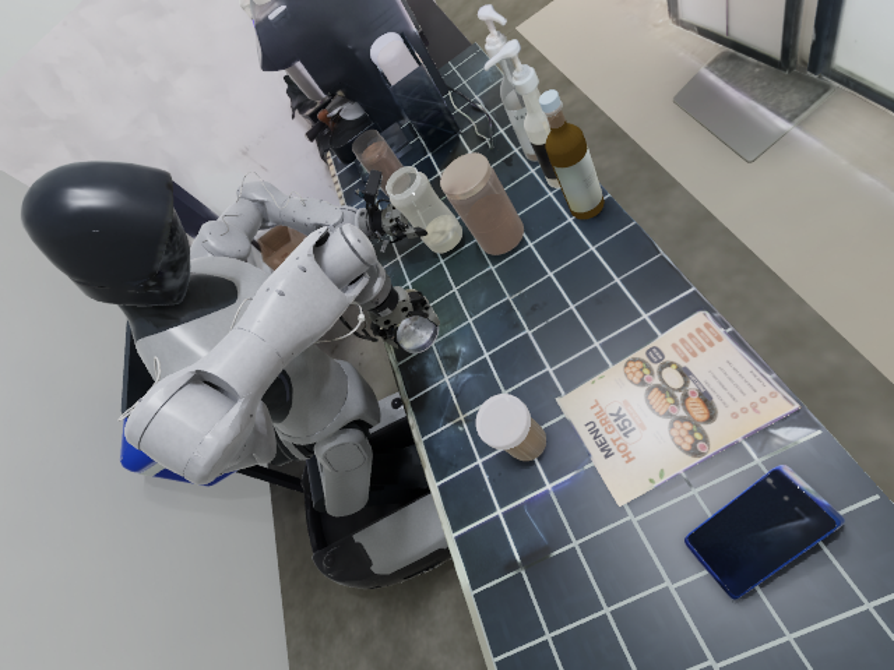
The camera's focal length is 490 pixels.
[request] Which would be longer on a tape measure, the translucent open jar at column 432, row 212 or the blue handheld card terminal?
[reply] the translucent open jar
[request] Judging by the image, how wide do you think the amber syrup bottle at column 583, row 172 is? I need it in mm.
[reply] 72 mm
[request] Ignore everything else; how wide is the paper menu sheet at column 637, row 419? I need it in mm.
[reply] 211 mm
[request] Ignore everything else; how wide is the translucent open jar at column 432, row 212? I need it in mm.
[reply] 80 mm
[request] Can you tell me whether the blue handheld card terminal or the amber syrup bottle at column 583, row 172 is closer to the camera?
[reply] the blue handheld card terminal
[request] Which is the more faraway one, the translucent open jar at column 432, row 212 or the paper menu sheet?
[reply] the translucent open jar
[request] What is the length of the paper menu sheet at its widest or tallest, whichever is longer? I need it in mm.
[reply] 299 mm
